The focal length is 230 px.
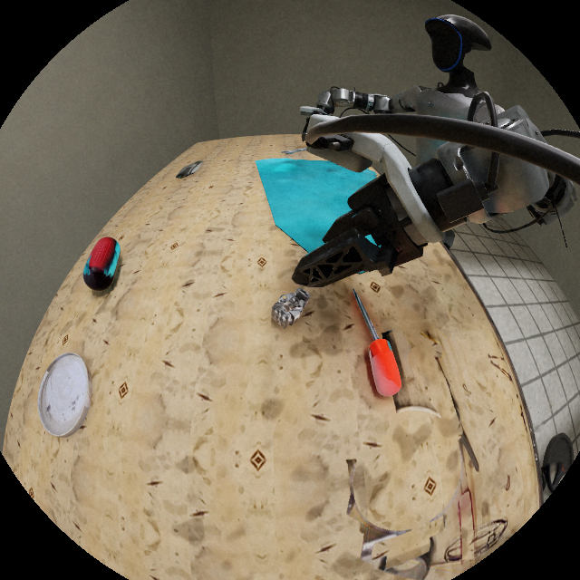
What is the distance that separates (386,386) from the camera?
0.547ft

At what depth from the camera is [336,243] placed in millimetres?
146

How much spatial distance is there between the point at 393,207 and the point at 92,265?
0.348 meters

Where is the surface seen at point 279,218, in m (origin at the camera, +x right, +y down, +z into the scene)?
(-0.017, -0.117, 0.364)

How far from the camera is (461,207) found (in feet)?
0.300

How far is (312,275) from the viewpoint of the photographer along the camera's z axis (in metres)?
0.169

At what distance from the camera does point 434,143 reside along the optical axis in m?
0.345

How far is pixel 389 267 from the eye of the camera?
128mm

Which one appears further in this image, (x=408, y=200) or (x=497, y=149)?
(x=408, y=200)

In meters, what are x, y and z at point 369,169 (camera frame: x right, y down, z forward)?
(0.226, -0.342, 0.563)

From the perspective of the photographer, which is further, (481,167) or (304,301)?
(304,301)

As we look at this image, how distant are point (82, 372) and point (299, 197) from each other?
45.2 centimetres

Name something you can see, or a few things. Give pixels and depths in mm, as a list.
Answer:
- silver carburetor (285, 308): 206 mm
- orange handled screwdriver (382, 379): 171 mm
- red capsule (105, 265): 242 mm
- white lid (56, 402): 142 mm

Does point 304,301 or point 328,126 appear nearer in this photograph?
point 328,126

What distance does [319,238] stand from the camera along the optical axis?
1.073ft

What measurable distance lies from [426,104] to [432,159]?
0.423 meters

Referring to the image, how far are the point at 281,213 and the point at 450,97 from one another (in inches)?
16.55

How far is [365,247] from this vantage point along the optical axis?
0.440ft
